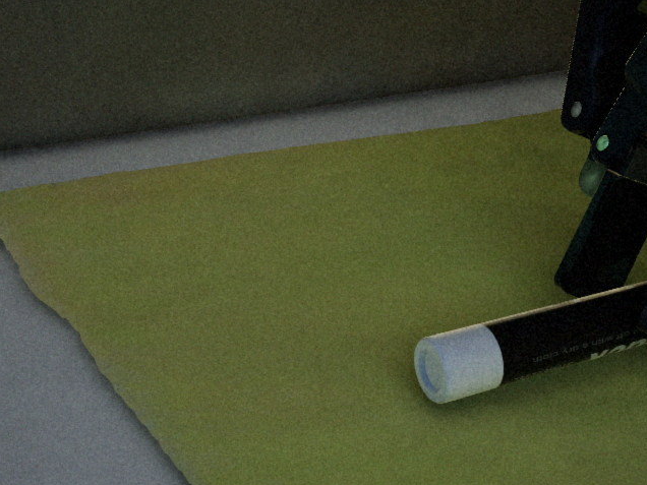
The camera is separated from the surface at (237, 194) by 58.8 cm.
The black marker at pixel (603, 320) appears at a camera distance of 43.4 cm.
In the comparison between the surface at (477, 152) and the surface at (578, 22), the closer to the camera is the surface at (578, 22).
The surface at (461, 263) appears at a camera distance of 51.9 cm.
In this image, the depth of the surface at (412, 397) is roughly 43.2 cm.
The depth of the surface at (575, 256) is 45.7 cm.
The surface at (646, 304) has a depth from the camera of 42.9 cm.
